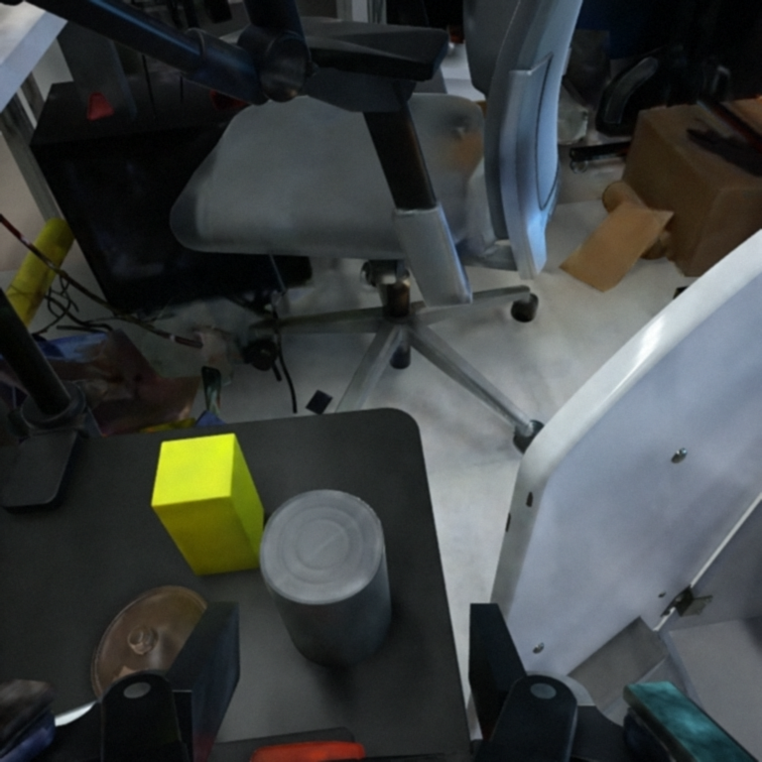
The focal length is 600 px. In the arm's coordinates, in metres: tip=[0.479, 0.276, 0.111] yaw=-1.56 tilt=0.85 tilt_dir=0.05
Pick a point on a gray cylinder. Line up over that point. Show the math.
Gray cylinder: at (339, 610)
Where the gripper would land: (372, 719)
Gap right in the picture ≈ -0.008 m
Gap up in the picture ≈ 0.018 m
Picture right, in the arm's axes = (cos(yaw), sin(yaw)) = (cos(-1.56), sin(-1.56)) = (0.011, -1.000)
Picture up, in the arm's axes = (-sin(yaw), cos(yaw)) = (1.000, 0.011)
Move = gap right × picture right + gap up × picture up = -0.008 × (0.011, -1.000) + 0.018 × (1.000, 0.011) = (0.018, 0.008) m
Target = tip + move = (0.479, 0.276) + (0.018, 0.008) = (0.497, 0.284) m
Distance to move = √(0.018² + 0.008²) = 0.01970 m
Lined up to begin with (within 0.02 m)? 0.01970 < 0.02, so yes
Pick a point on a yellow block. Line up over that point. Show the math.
Yellow block: at (213, 495)
Where the gripper would land: (372, 719)
Gap right in the picture ≈ -0.057 m
Gap up in the picture ≈ 0.061 m
Picture right, in the arm's axes = (cos(yaw), sin(yaw)) = (cos(-1.56), sin(-1.56)) = (0.011, -1.000)
Picture up, in the arm's axes = (-sin(yaw), cos(yaw)) = (1.000, 0.011)
Move = gap right × picture right + gap up × picture up = -0.057 × (0.011, -1.000) + 0.061 × (1.000, 0.011) = (0.060, 0.058) m
Target = tip + move = (0.479, 0.276) + (0.060, 0.058) = (0.539, 0.334) m
Distance to move = √(0.060² + 0.058²) = 0.083 m
Lined up to begin with (within 0.02 m)? 0.083 ≥ 0.02, so no
